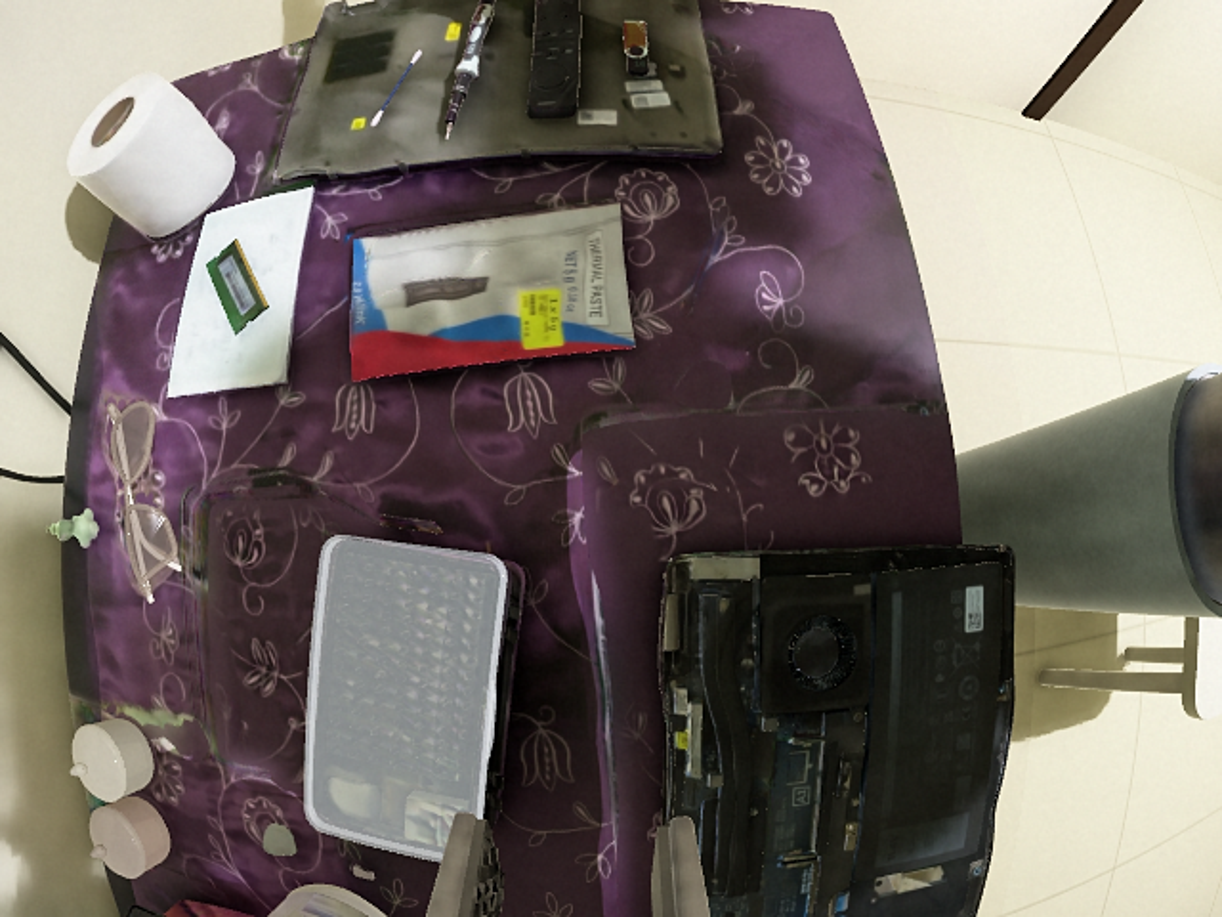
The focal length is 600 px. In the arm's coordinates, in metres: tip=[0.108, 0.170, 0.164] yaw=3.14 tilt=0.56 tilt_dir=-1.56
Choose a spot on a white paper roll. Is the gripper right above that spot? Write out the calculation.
White paper roll: pixel (153, 127)
Where the gripper would land: (600, 667)
Offset right in the image ≈ -0.286 m
Offset up in the image ≈ 0.311 m
Image right, in the arm's axes = (cos(yaw), sin(yaw)) = (cos(3.14), sin(3.14)) = (-1.000, 0.002)
Image up, in the arm's axes = (-sin(yaw), cos(yaw)) = (-0.002, -1.000)
Move = offset right × image right + offset up × image up = -0.286 × (-1.000, 0.002) + 0.311 × (-0.002, -1.000) = (0.285, -0.312) m
New position = tip + move = (0.108, 0.170) + (0.285, -0.312) = (0.393, -0.142) m
Distance to move = √(0.285² + (-0.312)²) = 0.423 m
Lined up (within 0.02 m)? 0.423 ≥ 0.02, so no
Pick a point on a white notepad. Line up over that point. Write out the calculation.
White notepad: pixel (268, 362)
Where the gripper would land: (600, 667)
Offset right in the image ≈ -0.208 m
Offset up in the image ≈ 0.172 m
Image right, in the arm's axes = (cos(yaw), sin(yaw)) = (cos(3.14), sin(3.14)) = (-1.000, 0.002)
Image up, in the arm's axes = (-sin(yaw), cos(yaw)) = (-0.002, -1.000)
Move = offset right × image right + offset up × image up = -0.208 × (-1.000, 0.002) + 0.172 × (-0.002, -1.000) = (0.208, -0.172) m
New position = tip + move = (0.108, 0.170) + (0.208, -0.172) = (0.316, -0.002) m
Distance to move = √(0.208² + (-0.172)²) = 0.270 m
Lined up before moving (within 0.02 m)? 0.270 ≥ 0.02, so no
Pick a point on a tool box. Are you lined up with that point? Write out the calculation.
Tool box: pixel (405, 734)
Where the gripper would land: (600, 667)
Offset right in the image ≈ -0.091 m
Offset up in the image ≈ -0.028 m
Image right, in the arm's axes = (cos(yaw), sin(yaw)) = (cos(3.14), sin(3.14)) = (-1.000, 0.002)
Image up, in the arm's axes = (-sin(yaw), cos(yaw)) = (-0.002, -1.000)
Move = offset right × image right + offset up × image up = -0.091 × (-1.000, 0.002) + (-0.028) × (-0.002, -1.000) = (0.091, 0.028) m
New position = tip + move = (0.108, 0.170) + (0.091, 0.028) = (0.199, 0.198) m
Distance to move = √(0.091² + 0.028²) = 0.095 m
Lined up (within 0.02 m)? 0.095 ≥ 0.02, so no
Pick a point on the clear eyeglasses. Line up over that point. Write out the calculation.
Clear eyeglasses: pixel (134, 425)
Where the gripper would land: (600, 667)
Offset right in the image ≈ -0.315 m
Offset up in the image ≈ 0.132 m
Image right, in the arm's axes = (cos(yaw), sin(yaw)) = (cos(3.14), sin(3.14)) = (-1.000, 0.002)
Image up, in the arm's axes = (-sin(yaw), cos(yaw)) = (-0.002, -1.000)
Move = offset right × image right + offset up × image up = -0.315 × (-1.000, 0.002) + 0.132 × (-0.002, -1.000) = (0.315, -0.133) m
New position = tip + move = (0.108, 0.170) + (0.315, -0.133) = (0.423, 0.037) m
Distance to move = √(0.315² + (-0.133)²) = 0.342 m
Lined up before moving (within 0.02 m)? 0.342 ≥ 0.02, so no
